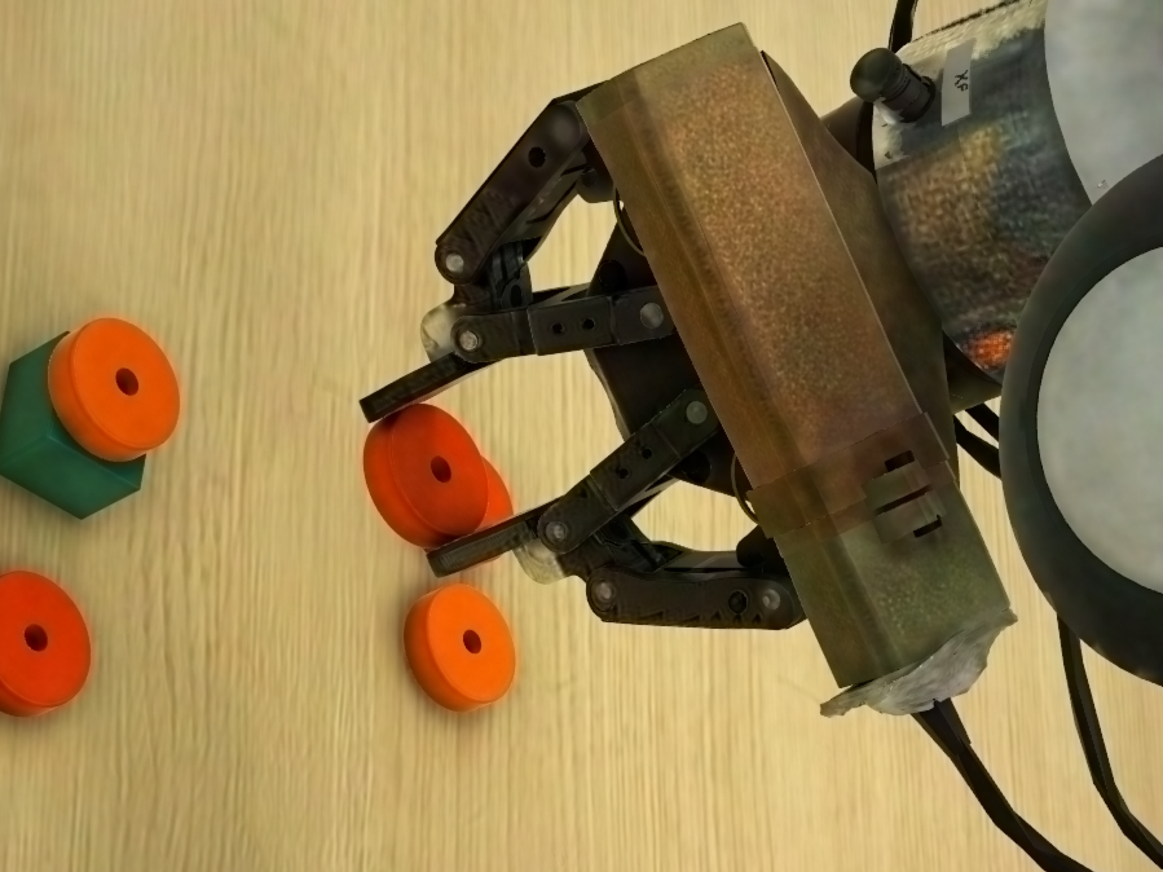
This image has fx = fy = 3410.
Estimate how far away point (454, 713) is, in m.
0.980
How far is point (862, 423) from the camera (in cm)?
69.7
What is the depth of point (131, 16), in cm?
98.0
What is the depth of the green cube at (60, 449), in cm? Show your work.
Actual size ≈ 4.5 cm
Endpoints: (9, 367), (99, 510)
Apparent size = √((99 − 9)² + (510 − 367)²) = 169 px
Distance = focal length × actual size / apparent size = 3410 × 4.5 / 169 = 90.8 cm
